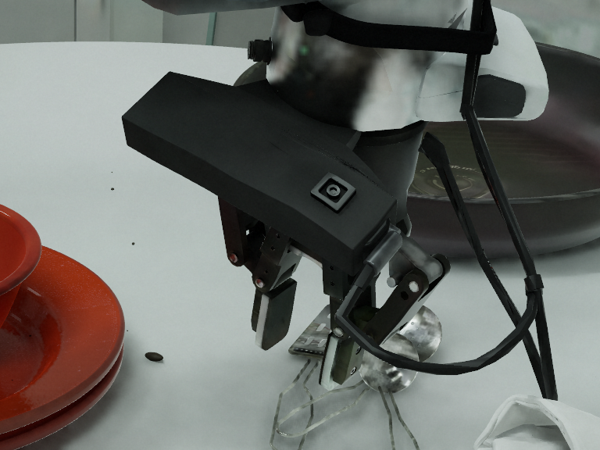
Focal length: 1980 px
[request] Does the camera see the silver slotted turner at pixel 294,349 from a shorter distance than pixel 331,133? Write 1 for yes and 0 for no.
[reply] 0
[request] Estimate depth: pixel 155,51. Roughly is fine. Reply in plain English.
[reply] Seen from the camera, pixel 155,51 lies at a depth of 160 cm.
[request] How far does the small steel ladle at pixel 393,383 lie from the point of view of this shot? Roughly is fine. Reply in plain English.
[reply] The depth at the small steel ladle at pixel 393,383 is 110 cm.
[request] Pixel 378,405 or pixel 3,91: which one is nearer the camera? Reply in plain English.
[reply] Between pixel 378,405 and pixel 3,91, the one more in the foreground is pixel 378,405.
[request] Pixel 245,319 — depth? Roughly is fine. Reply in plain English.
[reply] Pixel 245,319 sits 117 cm from the camera.
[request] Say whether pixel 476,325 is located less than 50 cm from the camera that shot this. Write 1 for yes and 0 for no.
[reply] 0
